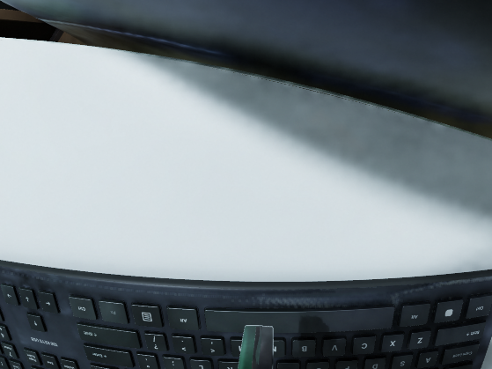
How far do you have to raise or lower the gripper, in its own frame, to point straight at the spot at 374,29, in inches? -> 4.8 inches up.
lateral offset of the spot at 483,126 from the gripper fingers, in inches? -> 5.9 inches right.
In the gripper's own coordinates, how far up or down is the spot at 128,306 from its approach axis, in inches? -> 1.3 inches down.
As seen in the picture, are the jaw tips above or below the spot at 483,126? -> Below.
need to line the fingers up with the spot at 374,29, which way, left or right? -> Right.
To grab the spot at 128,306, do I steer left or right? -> Left.
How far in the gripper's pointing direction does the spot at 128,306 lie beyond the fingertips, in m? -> Roughly 0.057 metres.
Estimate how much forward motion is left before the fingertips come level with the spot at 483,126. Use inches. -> Roughly 4.5 inches.
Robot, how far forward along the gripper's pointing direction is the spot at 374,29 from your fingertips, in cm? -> Roughly 1.9 centimetres.
